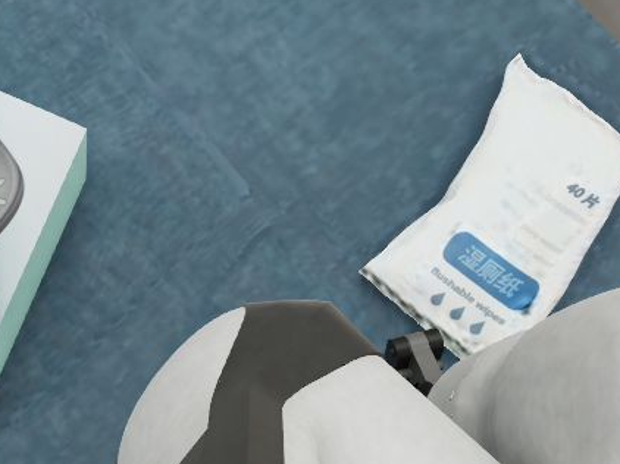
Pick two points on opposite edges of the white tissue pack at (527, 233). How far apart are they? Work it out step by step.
True span ≈ 9.4 cm
Opposite edges: (454, 180), (577, 269)
Apparent span = √((577 − 454)² + (269 − 180)²) = 152 px
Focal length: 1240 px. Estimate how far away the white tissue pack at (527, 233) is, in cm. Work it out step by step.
Depth = focal length × true span ÷ apparent span = 1240 × 9.4 ÷ 152 = 76.7 cm
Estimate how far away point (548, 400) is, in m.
0.377
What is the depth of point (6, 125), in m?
0.686
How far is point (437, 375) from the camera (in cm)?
58.2
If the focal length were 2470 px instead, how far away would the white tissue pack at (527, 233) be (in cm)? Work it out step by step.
Depth = focal length × true span ÷ apparent span = 2470 × 9.4 ÷ 152 = 152.8 cm
